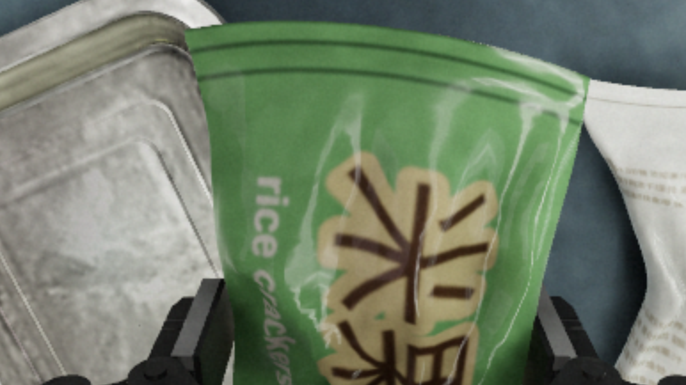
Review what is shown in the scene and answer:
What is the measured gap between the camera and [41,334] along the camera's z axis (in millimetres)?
286

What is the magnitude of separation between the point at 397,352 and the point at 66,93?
182 millimetres

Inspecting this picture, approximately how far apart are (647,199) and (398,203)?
0.118 meters

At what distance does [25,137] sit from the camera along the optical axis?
0.896 feet

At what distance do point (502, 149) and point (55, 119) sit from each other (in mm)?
192

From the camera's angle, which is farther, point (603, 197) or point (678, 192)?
point (603, 197)

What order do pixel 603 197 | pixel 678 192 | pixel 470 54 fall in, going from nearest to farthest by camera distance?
pixel 470 54 → pixel 678 192 → pixel 603 197

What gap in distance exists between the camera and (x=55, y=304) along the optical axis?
0.284 metres

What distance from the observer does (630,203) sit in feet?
0.772

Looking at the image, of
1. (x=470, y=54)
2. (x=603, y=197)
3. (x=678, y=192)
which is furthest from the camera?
(x=603, y=197)

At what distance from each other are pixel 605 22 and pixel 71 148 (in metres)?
0.217

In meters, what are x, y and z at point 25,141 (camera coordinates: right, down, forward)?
(-0.127, -0.021, 0.273)

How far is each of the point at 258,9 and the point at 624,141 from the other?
5.72 inches

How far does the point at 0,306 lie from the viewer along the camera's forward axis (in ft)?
0.934

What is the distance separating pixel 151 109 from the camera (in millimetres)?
269

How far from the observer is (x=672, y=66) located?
262 millimetres

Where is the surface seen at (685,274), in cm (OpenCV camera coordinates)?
(12.1, 2.9, 23.3)

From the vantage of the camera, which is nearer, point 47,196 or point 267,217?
point 267,217

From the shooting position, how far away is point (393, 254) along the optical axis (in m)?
0.151

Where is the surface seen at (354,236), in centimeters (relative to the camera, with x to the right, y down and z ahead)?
(0.3, 1.1, 15.7)

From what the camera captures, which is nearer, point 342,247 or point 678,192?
point 342,247

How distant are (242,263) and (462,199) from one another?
54 millimetres

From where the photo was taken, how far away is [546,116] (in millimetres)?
151
